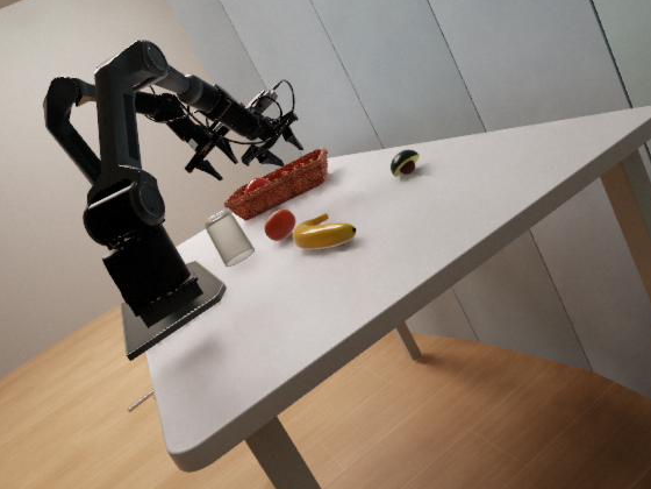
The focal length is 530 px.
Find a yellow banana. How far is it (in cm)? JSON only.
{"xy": [312, 240], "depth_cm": 82.1}
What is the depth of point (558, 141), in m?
0.741
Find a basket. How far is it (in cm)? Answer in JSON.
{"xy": [316, 163], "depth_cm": 129.8}
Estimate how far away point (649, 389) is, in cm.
119.0
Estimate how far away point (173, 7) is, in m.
2.085
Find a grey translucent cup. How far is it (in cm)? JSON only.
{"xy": [238, 250], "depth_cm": 102.3}
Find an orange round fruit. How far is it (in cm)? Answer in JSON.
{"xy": [278, 231], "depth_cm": 98.2}
